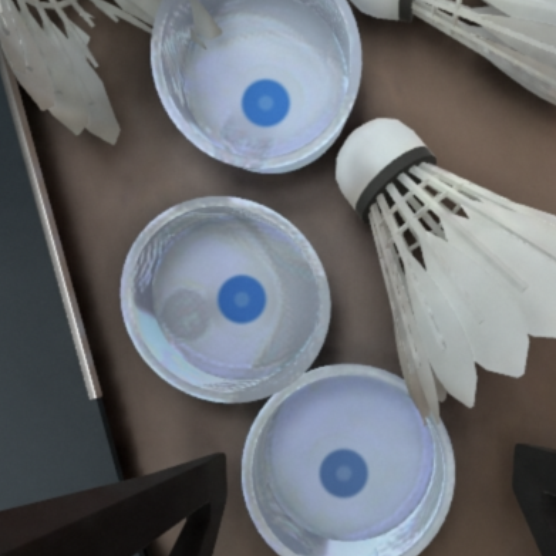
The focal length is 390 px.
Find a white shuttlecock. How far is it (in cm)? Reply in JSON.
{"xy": [506, 256], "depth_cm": 8.9}
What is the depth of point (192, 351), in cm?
13.0
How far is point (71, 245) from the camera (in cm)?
13.3
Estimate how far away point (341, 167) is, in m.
0.114
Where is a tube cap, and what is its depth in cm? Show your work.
Location: (367, 494)
Edges: (274, 395), (420, 553)
Apparent size = sqrt((420 - 274)^2 + (553 - 395)^2) = 215 px
Actual size: about 6.5 cm
Depth = focal length * actual size / apparent size = 390 * 6.5 / 215 = 11.8 cm
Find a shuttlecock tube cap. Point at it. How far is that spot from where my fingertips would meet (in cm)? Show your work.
Where the fingertips would meet: at (369, 469), depth: about 11.3 cm
Shuttlecock tube cap: at (246, 91), depth: about 13.2 cm
Ahead = object depth - fingertip depth = 13.2 - 11.3 = 1.9 cm
Right of the fingertips: about -3.9 cm
Down from the fingertips: about -11.9 cm
Straight-line distance = sqrt(ahead^2 + right^2 + down^2) = sqrt(1.9^2 + (-3.9)^2 + (-11.9)^2) = 12.7 cm
